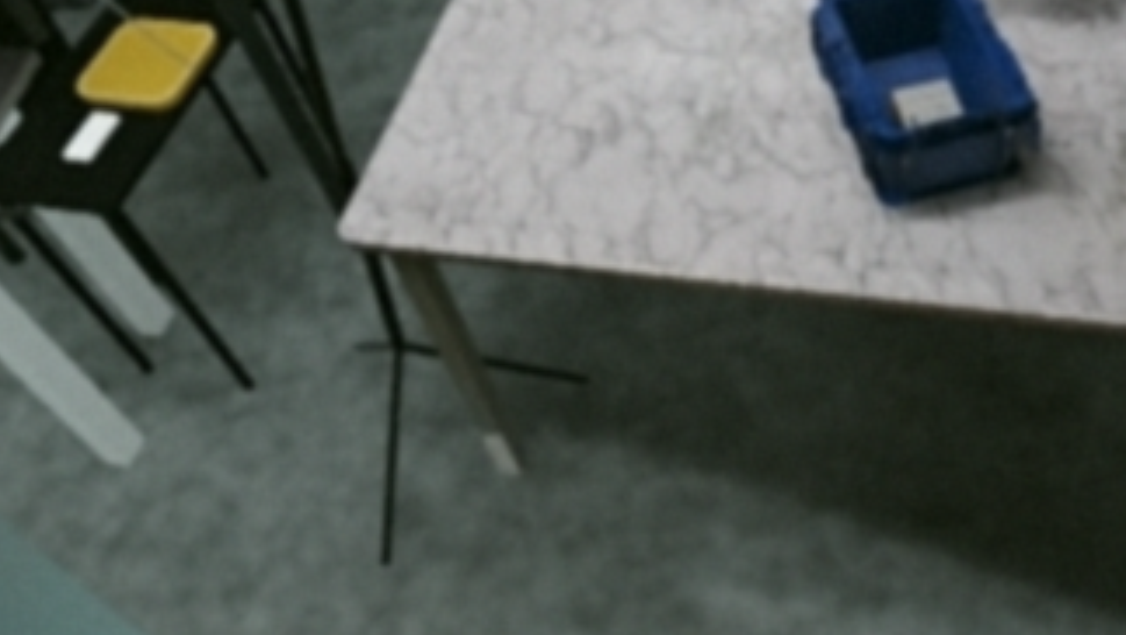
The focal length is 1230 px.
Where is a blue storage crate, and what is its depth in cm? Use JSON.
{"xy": [887, 19], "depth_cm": 173.1}
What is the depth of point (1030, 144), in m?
1.60
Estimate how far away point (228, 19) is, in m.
2.19
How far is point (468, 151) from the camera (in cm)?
176.0
